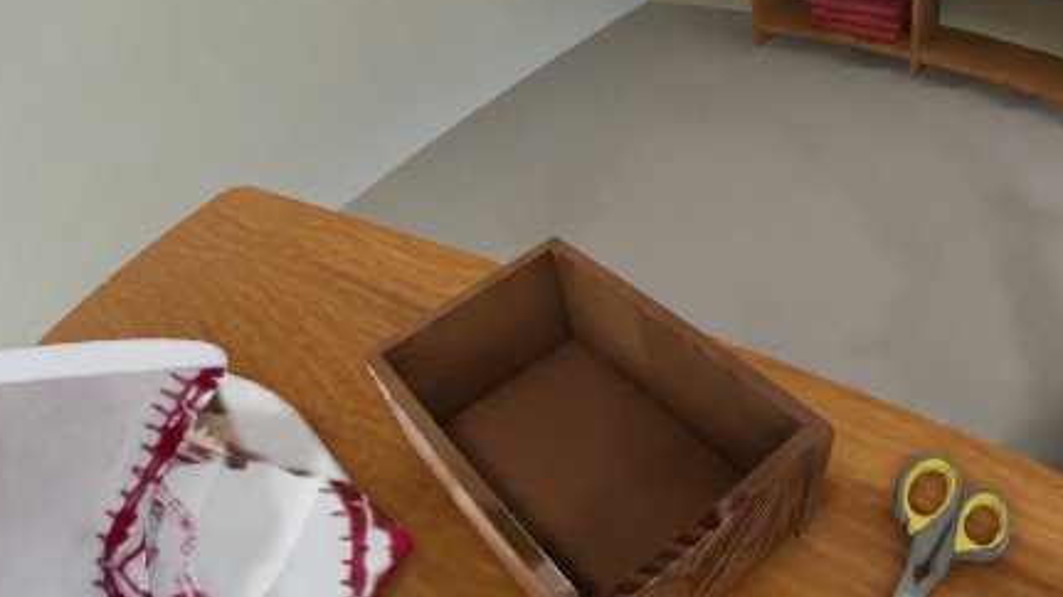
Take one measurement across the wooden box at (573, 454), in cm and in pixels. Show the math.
Physical span ~ 13.9 cm
Edges: (479, 532), (713, 340)
Span in the image = sqrt((713 - 479)**2 + (532 - 340)**2) = 303 px
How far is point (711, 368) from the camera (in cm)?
30.2
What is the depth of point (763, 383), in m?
0.28
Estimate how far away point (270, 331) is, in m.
0.53
